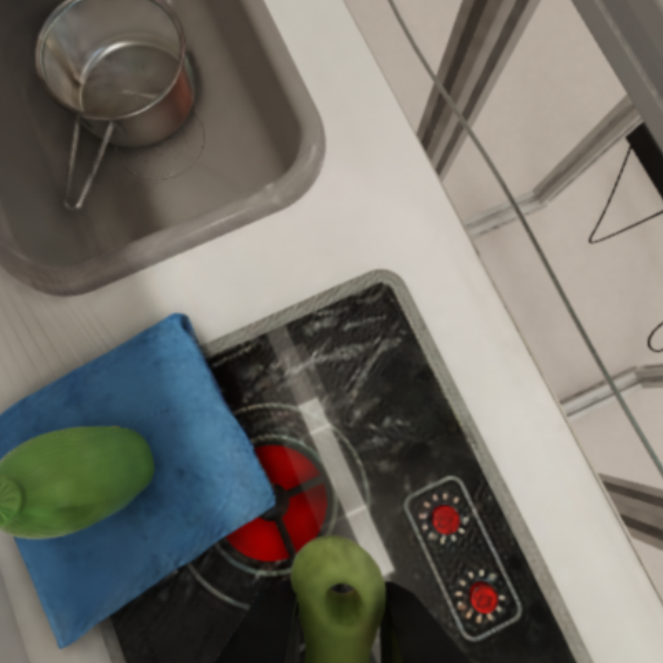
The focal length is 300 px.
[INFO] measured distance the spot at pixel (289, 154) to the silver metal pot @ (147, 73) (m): 0.143
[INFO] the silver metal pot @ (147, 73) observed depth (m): 0.248
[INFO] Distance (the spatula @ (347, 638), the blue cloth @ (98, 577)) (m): 0.118
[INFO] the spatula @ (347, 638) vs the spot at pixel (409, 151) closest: spatula @ (347, 638)
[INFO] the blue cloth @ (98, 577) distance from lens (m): 0.111
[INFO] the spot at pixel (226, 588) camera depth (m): 0.116
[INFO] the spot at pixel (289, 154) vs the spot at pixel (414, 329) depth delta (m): 0.056
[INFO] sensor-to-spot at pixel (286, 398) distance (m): 0.138
